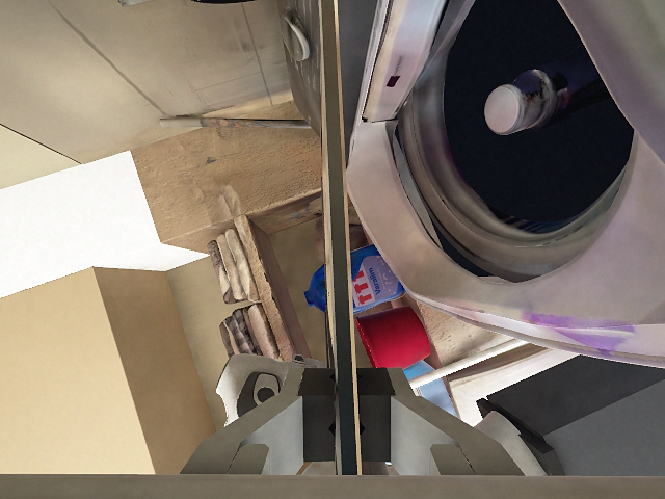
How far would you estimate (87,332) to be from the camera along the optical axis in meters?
0.695

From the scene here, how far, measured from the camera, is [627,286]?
0.189 m

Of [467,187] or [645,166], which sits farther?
[467,187]

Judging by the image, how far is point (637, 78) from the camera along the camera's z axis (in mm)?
110

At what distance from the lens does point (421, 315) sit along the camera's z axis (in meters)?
0.746

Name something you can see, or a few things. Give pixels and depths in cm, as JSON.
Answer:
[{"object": "red tub", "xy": [402, 324], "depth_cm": 75.3}, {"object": "grey pole", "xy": [281, 125], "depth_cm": 70.3}, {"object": "grey checked cloth", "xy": [240, 323], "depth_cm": 71.2}, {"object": "thin dark panel", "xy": [345, 352], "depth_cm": 6.6}, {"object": "towel", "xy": [218, 260], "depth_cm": 73.2}, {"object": "broom handle", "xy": [469, 360], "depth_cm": 70.8}]

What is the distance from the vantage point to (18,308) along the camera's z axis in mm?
693

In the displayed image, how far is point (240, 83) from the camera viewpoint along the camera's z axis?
0.661 m

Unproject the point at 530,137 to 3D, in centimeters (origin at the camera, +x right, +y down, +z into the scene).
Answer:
(49.6, -27.9, 64.6)

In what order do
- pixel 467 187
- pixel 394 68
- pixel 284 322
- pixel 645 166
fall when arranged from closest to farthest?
pixel 645 166
pixel 394 68
pixel 467 187
pixel 284 322

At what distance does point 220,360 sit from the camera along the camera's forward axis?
1.014 metres

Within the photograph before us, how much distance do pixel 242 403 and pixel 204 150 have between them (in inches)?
26.33

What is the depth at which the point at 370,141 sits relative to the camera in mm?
589

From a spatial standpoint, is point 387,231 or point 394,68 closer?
point 394,68

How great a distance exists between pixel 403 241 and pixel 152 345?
0.825m

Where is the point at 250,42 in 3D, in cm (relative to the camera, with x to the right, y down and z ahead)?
(-17.7, -45.0, 56.8)

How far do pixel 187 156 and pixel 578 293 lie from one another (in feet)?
2.882

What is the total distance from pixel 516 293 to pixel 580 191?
43.6 centimetres
